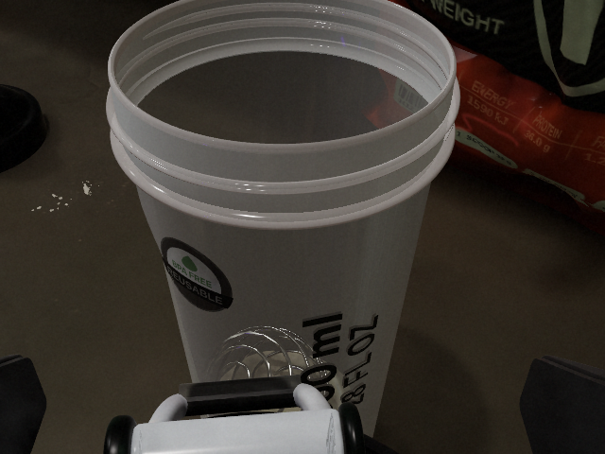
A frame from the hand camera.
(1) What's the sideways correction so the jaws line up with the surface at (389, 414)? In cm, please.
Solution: 4.3 cm to the right
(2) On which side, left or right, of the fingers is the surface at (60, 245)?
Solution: Left
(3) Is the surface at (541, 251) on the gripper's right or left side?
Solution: Right
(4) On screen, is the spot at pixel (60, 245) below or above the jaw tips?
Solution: Above
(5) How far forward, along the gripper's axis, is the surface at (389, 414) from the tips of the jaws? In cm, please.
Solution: Roughly 12.1 cm
